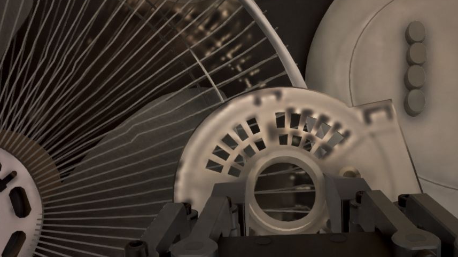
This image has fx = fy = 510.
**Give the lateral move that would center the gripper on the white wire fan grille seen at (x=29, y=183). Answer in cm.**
Left 14.7 cm.

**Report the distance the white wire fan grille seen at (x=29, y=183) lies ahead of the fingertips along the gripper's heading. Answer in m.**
0.064 m.

